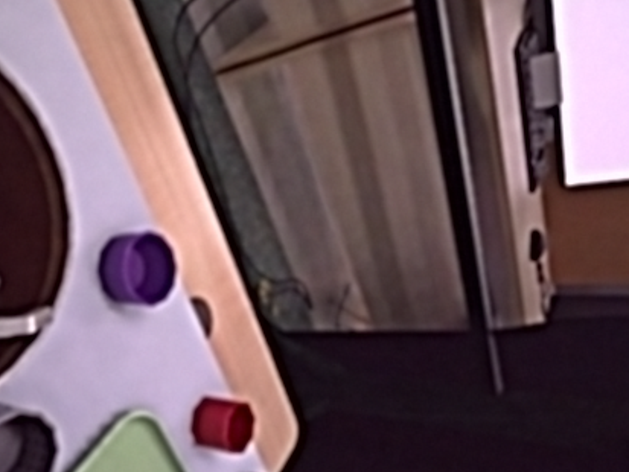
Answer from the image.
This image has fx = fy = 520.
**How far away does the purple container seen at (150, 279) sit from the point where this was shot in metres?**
0.408m.

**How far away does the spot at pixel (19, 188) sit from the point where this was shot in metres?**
0.242m.

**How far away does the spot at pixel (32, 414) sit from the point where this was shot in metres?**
0.269m.

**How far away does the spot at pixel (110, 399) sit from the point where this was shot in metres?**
0.372m.

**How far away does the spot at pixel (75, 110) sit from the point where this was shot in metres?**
0.365m.

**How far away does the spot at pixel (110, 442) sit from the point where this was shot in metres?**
0.364m.

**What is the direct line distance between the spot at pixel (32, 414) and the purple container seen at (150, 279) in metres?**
0.157m.

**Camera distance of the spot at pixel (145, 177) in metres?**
0.454m.

